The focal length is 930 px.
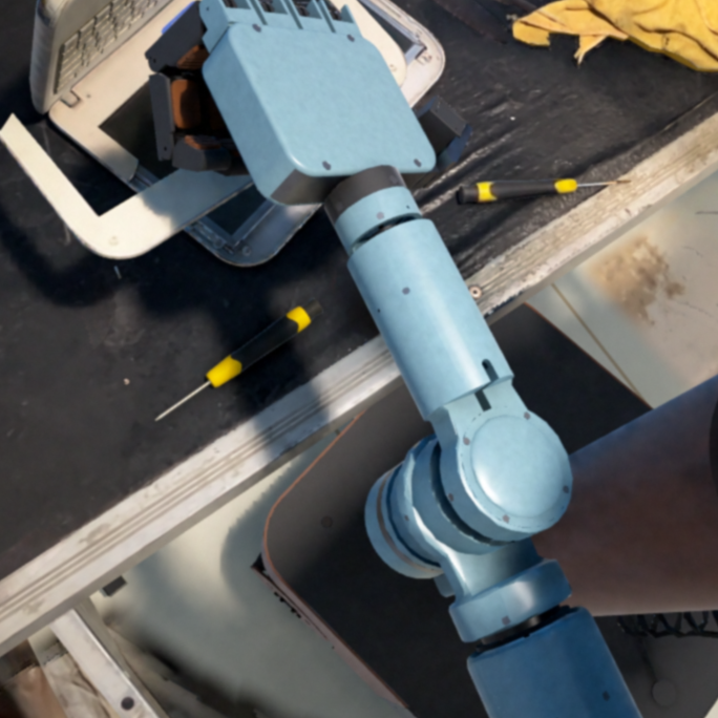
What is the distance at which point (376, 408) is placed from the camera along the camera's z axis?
112.8 cm

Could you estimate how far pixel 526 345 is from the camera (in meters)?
1.174

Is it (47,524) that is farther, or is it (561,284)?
(561,284)

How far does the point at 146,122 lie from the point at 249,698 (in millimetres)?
867

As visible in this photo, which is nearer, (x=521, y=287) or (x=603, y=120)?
(x=521, y=287)

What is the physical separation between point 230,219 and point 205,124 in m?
0.170

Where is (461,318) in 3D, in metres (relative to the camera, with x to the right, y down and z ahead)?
(0.048, -0.019, 0.434)

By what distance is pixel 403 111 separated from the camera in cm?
50.2

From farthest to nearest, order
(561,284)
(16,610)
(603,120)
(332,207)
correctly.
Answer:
(561,284)
(603,120)
(16,610)
(332,207)

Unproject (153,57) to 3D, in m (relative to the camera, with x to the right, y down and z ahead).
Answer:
(-0.110, -0.162, 0.495)

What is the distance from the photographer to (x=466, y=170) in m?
0.732

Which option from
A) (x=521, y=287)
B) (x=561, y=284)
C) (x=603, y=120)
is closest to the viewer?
(x=521, y=287)

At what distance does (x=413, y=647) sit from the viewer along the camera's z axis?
105.5 centimetres

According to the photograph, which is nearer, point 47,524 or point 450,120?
point 450,120

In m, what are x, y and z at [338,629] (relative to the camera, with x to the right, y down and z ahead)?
(-0.023, 0.304, 1.050)

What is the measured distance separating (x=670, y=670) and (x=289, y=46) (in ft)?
2.936

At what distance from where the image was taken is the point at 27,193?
68.2cm

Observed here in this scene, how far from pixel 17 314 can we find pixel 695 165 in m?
0.541

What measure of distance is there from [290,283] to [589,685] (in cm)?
36.7

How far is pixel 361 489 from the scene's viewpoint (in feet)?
3.602

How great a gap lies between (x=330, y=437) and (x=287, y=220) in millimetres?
732

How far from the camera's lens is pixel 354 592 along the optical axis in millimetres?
1064

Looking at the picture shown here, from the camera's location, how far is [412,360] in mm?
437
